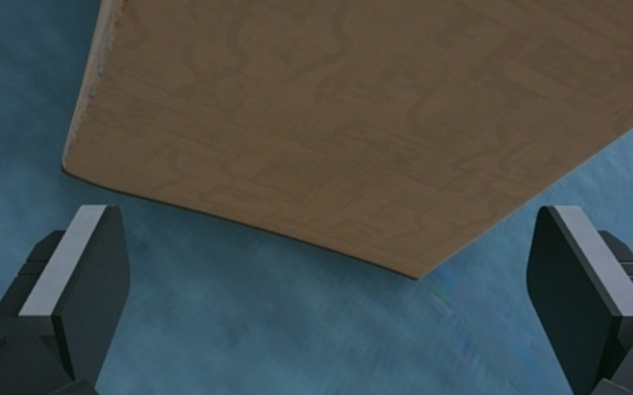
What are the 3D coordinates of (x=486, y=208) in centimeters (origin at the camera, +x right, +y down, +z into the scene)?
(5.1, 0.3, 20.4)

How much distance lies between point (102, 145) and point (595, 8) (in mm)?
123

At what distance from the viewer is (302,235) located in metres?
0.221

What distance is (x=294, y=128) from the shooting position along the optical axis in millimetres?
173

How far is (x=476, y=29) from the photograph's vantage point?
0.146m

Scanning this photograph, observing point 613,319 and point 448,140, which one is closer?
point 613,319

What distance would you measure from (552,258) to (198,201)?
0.109 m

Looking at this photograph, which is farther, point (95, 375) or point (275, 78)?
point (275, 78)

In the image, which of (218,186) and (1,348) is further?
(218,186)

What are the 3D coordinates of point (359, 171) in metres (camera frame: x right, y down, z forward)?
(0.012, -0.007, 0.188)

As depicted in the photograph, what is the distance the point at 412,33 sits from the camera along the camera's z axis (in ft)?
0.481

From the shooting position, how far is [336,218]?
211mm

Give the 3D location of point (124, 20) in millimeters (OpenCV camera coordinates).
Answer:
(-41, -38, 146)

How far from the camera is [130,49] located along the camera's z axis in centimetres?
15.2

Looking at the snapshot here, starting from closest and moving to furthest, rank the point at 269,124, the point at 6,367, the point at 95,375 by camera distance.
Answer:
the point at 6,367 → the point at 95,375 → the point at 269,124

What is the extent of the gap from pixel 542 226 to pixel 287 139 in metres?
0.069

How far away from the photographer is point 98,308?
12.4 cm

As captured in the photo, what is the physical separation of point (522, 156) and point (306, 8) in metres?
0.076

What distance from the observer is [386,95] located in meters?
0.162

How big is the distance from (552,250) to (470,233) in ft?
0.278

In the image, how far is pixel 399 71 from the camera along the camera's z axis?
0.156 m

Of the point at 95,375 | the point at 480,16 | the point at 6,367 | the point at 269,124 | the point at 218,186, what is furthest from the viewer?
the point at 218,186

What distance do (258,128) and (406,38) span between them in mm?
46
